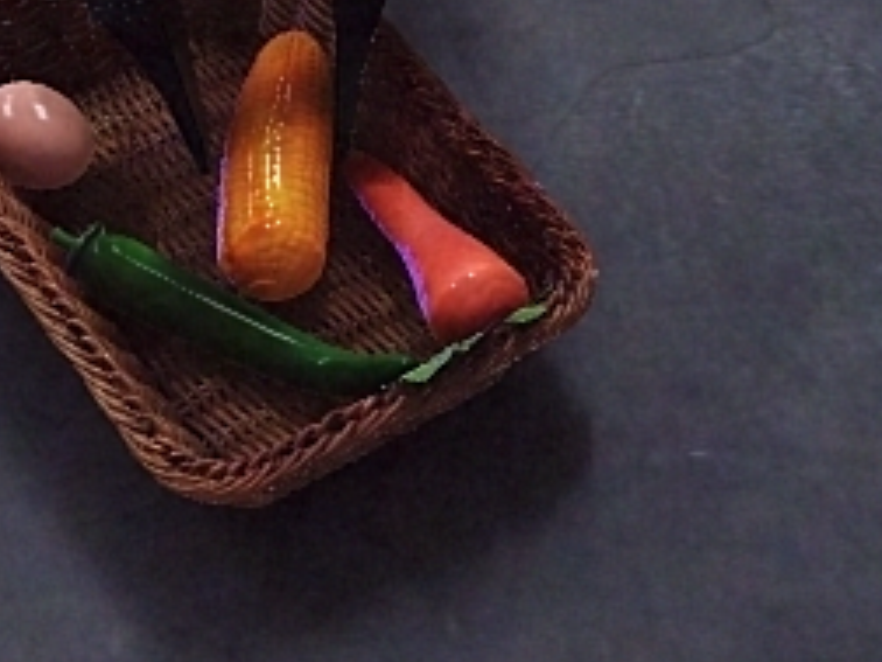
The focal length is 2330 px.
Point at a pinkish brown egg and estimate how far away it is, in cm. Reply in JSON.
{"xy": [57, 141], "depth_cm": 96.5}
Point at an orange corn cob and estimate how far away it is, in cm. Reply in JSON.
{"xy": [260, 155], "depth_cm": 94.7}
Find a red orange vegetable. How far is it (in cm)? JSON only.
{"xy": [446, 271], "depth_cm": 90.0}
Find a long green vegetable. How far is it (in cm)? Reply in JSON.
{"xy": [222, 334], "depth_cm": 92.1}
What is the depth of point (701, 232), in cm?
100.1
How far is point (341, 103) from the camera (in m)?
0.958
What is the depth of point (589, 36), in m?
1.075
